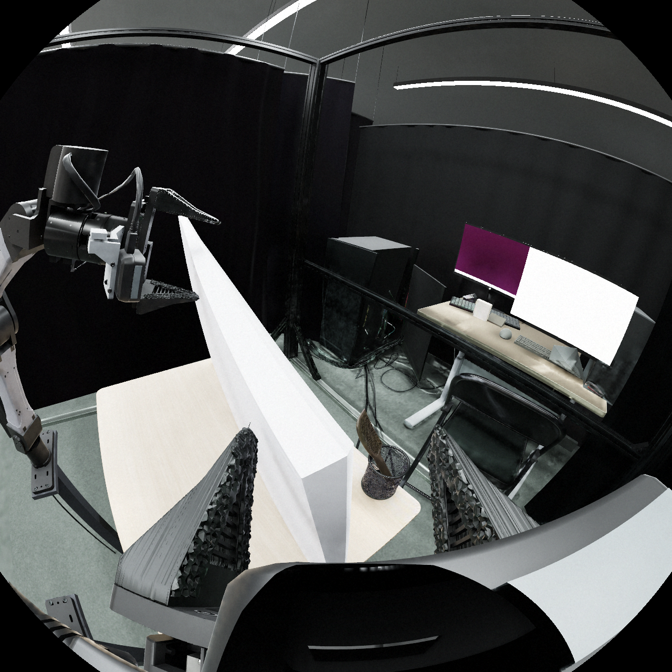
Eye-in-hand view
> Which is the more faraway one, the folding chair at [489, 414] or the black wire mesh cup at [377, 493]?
folding chair
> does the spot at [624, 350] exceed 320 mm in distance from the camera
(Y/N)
Y.
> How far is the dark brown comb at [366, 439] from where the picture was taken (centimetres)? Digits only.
52.7
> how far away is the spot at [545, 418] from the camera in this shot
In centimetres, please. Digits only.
65.3
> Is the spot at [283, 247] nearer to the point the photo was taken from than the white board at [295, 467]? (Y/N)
N.
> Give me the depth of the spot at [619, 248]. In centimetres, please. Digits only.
102.0
